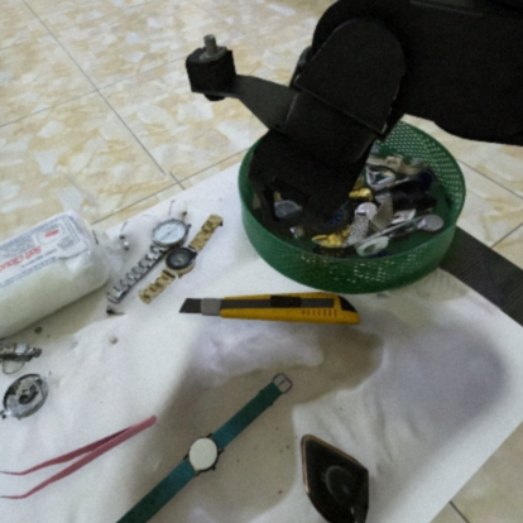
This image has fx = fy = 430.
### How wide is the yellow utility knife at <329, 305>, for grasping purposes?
1.0 inches

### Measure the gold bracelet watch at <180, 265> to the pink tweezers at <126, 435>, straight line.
6.3 inches

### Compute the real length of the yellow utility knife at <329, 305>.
6.3 inches

